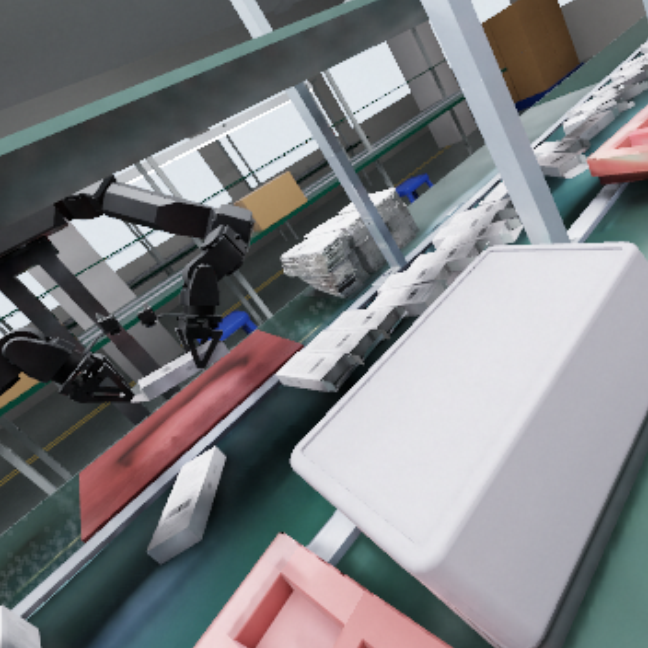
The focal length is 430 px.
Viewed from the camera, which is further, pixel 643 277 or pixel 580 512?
pixel 643 277

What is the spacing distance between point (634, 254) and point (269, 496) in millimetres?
538

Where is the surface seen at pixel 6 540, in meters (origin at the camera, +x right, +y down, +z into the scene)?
(-0.598, 0.411, 1.073)

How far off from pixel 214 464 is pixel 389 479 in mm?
471

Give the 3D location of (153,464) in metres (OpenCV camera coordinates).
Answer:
(-0.289, 0.246, 0.918)

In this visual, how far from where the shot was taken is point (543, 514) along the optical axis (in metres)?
0.291

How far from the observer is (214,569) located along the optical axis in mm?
590

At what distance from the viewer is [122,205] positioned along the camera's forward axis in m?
1.125

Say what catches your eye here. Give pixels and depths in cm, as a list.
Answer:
- red mat [231, 383]: 102.6 cm
- bin [440, 472]: 31.9 cm

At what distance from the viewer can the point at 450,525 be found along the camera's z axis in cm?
28.0

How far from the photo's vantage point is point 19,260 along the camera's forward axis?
1.204 metres

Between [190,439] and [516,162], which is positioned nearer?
[516,162]

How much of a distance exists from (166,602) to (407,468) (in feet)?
1.336

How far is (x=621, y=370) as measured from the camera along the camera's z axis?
33.0 centimetres

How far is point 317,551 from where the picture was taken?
482 mm

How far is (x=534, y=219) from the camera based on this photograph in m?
0.581

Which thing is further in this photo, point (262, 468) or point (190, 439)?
point (190, 439)

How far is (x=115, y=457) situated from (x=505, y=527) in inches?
37.93
